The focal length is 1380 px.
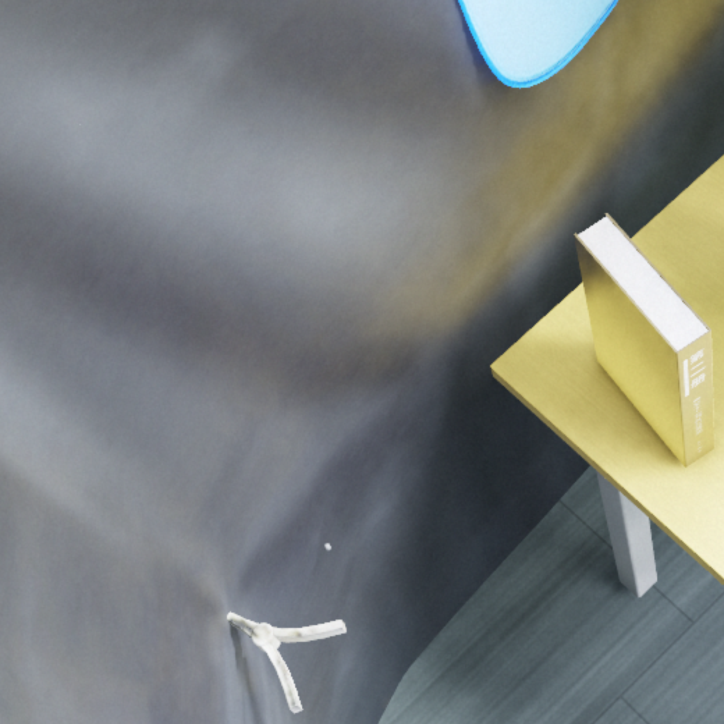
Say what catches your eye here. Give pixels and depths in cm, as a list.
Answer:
- brown book [669,366]: 128.8 cm

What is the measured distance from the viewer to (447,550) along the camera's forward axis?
202.0cm

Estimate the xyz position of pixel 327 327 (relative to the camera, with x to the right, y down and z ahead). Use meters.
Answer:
(-0.032, -0.032, 1.290)

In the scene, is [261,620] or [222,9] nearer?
[222,9]

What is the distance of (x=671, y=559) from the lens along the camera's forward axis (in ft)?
7.186

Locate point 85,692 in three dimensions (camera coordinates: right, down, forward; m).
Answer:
(-0.188, 0.225, 0.938)

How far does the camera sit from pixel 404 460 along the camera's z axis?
169.3 centimetres

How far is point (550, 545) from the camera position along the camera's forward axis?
2.246 metres

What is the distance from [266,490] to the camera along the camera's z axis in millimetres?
1320

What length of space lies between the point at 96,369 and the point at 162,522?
0.182 metres

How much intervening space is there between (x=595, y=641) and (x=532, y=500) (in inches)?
9.44

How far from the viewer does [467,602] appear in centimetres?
223.6

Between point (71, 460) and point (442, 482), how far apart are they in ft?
2.957

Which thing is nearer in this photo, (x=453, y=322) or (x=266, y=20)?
(x=266, y=20)

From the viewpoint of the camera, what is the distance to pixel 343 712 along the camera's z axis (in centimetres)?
196.8

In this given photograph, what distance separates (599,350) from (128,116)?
0.725m

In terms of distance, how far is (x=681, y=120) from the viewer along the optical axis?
1723 mm

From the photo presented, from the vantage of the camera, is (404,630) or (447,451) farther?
(404,630)
